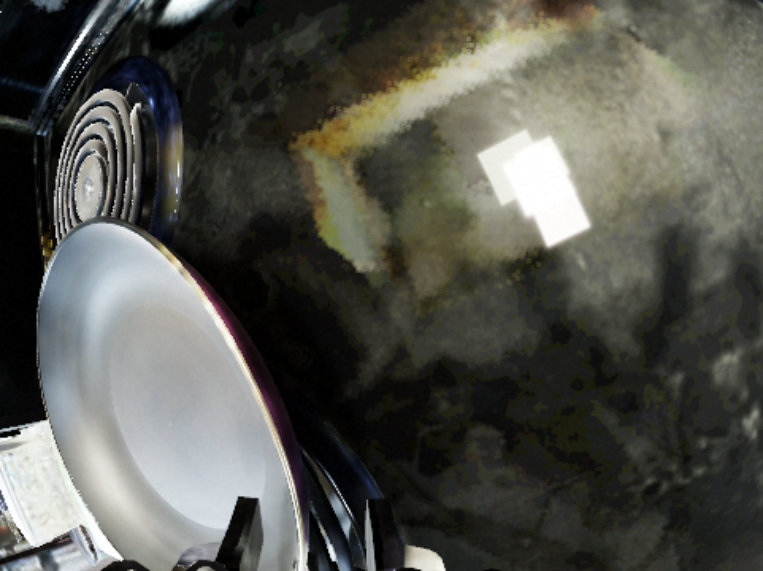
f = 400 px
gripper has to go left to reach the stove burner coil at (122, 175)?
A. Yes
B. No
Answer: A.
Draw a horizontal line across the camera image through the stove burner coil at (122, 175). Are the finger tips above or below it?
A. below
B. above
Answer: A.
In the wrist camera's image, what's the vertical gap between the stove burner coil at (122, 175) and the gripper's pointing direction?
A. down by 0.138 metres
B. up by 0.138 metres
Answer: B.
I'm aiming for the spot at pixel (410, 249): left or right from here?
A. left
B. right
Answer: B.
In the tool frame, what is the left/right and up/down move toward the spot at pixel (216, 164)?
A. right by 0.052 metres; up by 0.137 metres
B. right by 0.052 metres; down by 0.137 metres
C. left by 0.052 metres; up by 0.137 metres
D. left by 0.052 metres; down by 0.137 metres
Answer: C.
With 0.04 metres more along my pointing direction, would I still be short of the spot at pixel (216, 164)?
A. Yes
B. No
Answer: A.
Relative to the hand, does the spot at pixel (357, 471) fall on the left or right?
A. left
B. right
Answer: B.
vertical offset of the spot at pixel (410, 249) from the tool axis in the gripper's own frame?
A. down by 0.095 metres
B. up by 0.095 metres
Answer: B.
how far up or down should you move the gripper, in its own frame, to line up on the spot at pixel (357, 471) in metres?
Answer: Up by 0.003 metres
